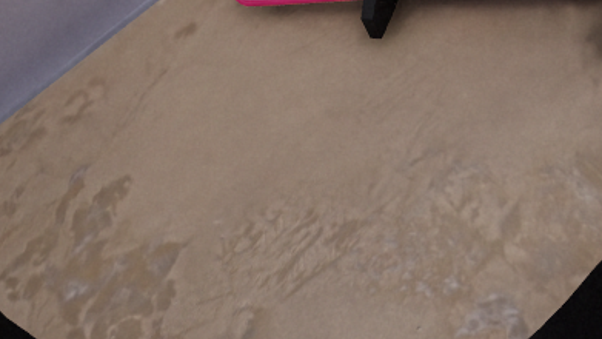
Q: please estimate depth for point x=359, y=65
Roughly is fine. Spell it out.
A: thirty-four centimetres
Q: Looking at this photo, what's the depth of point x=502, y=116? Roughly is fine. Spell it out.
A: twenty-eight centimetres
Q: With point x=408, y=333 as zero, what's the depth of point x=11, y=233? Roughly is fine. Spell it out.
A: seventeen centimetres
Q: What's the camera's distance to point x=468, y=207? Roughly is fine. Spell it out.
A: twenty-seven centimetres
